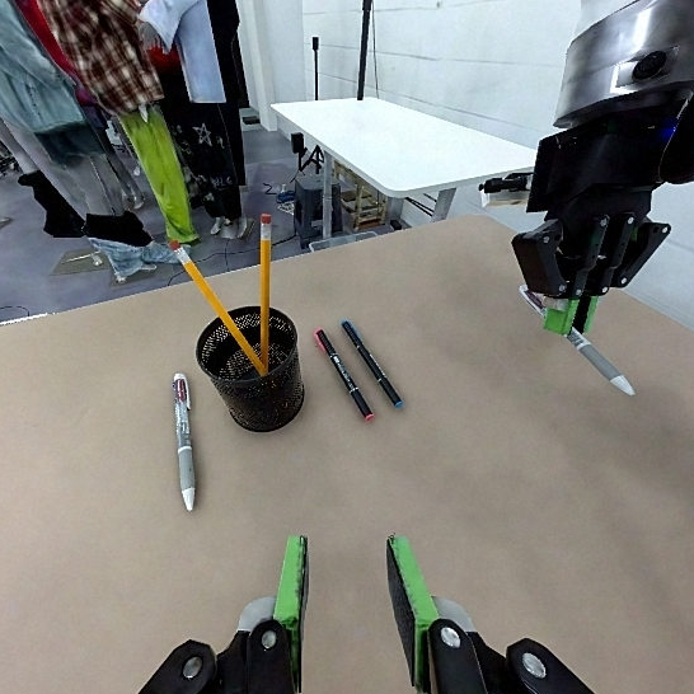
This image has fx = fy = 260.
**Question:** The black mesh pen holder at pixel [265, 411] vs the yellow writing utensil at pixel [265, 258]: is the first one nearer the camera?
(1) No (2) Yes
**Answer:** (1)

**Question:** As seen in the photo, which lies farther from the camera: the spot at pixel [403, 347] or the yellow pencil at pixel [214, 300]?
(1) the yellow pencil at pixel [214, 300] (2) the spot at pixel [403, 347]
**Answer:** (2)

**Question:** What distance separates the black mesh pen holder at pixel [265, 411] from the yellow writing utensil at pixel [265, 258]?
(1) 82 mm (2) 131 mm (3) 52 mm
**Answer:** (2)

